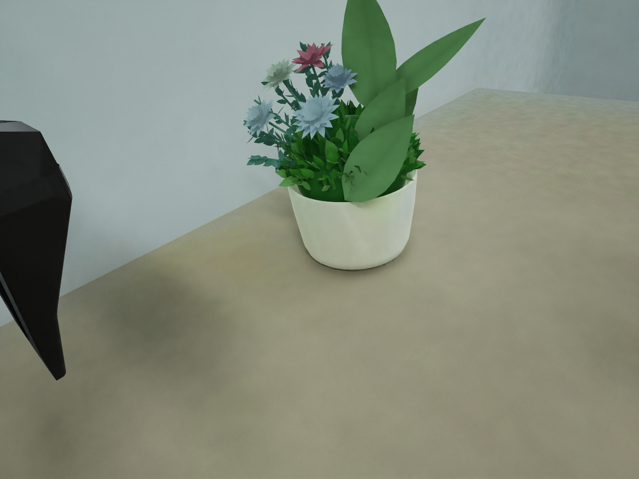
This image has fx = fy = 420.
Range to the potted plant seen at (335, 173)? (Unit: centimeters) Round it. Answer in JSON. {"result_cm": 34}
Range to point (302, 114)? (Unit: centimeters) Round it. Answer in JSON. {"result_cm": 32}
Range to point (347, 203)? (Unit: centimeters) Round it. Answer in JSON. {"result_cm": 35}
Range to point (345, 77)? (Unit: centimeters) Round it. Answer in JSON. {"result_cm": 33}
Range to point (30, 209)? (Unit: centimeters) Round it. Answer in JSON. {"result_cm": 10}
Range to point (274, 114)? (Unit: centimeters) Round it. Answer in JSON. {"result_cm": 39}
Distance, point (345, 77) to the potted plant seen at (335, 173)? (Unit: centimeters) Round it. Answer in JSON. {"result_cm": 7}
